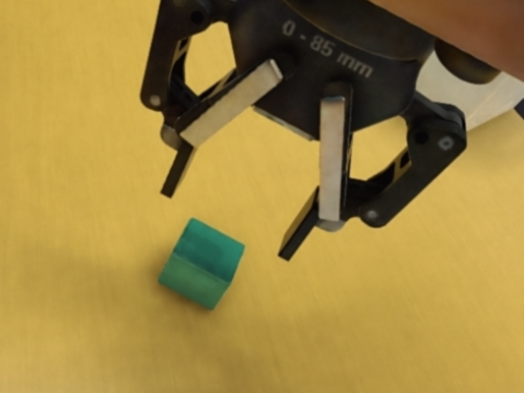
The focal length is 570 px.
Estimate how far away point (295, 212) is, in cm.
43.6
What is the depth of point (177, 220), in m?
0.380
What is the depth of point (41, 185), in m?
0.354
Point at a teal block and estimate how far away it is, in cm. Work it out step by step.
Pixel: (195, 273)
Edge pixels: (185, 297), (220, 232)
Apparent size = √((220 - 185)² + (297 - 232)²) = 74 px
Actual size ≈ 4.4 cm
Depth = focal length × actual size / apparent size = 570 × 4.4 / 74 = 33.9 cm
